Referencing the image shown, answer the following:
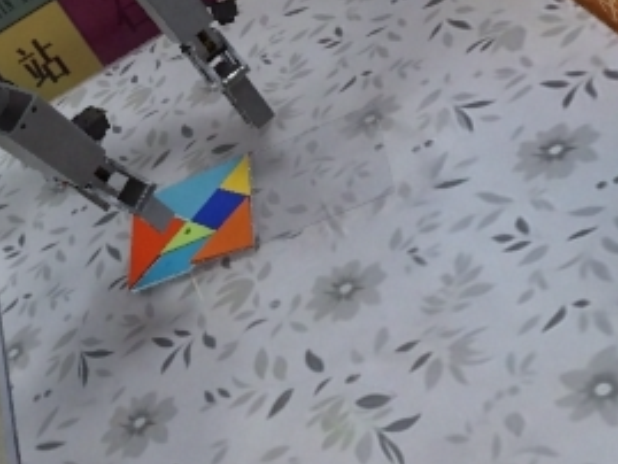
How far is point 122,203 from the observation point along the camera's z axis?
953 millimetres

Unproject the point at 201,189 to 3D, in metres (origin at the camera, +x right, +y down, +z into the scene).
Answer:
(-0.117, -0.046, 1.171)

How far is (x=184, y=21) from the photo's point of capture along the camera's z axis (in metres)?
1.051

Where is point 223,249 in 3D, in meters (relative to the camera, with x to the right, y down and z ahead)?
(-0.085, 0.017, 1.084)

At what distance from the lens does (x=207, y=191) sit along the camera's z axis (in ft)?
3.816

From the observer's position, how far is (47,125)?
2.927 ft

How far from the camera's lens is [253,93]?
110.1 cm

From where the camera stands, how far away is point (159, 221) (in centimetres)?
100.9

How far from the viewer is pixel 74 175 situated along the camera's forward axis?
0.928 m

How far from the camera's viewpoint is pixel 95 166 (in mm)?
941
